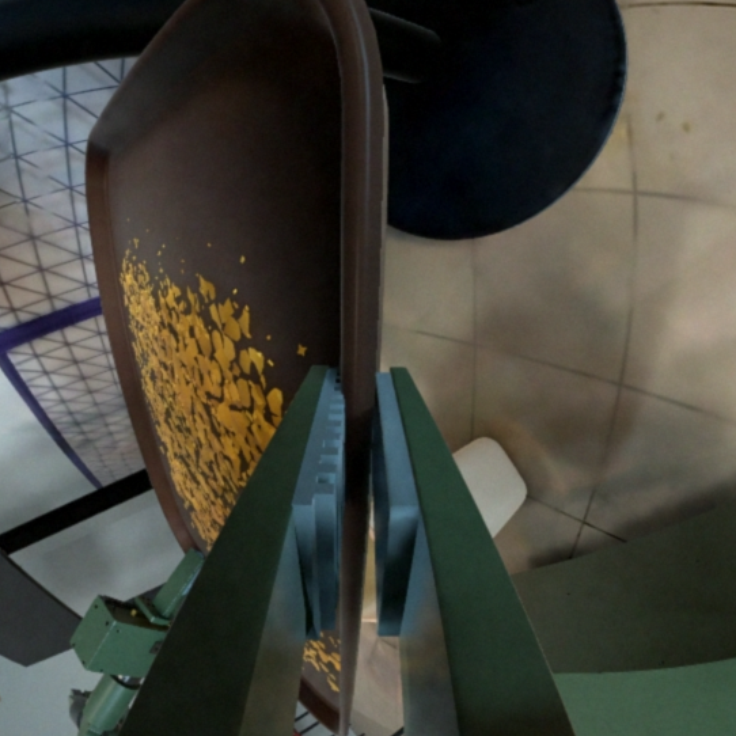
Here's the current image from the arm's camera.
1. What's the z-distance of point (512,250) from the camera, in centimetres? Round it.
42
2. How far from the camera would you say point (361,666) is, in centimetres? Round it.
140
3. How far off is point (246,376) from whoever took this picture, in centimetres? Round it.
13
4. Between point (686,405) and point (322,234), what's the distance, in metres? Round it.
0.41
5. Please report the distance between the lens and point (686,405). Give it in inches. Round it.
12
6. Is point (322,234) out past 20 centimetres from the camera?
No
